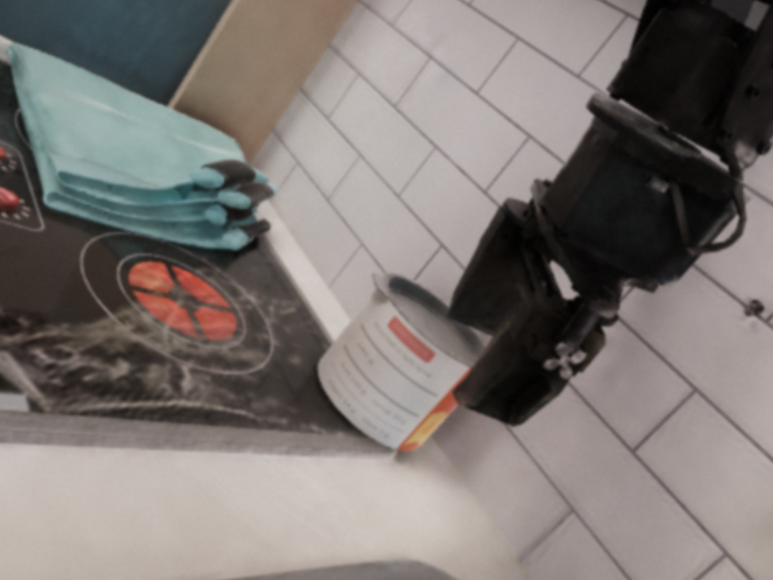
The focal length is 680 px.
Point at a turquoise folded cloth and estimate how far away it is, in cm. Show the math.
Location: (195, 178)
Opposite edges: (23, 119), (268, 229)
Size in the image = sqrt((268 - 23)^2 + (229 - 119)^2) = 269 px
Actual size: about 13.6 cm
Distance from the camera = focal length * actual size / size in the image = 680 * 13.6 / 269 = 34.4 cm
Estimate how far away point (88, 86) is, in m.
0.40
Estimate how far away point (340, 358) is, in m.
0.31
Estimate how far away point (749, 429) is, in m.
0.26
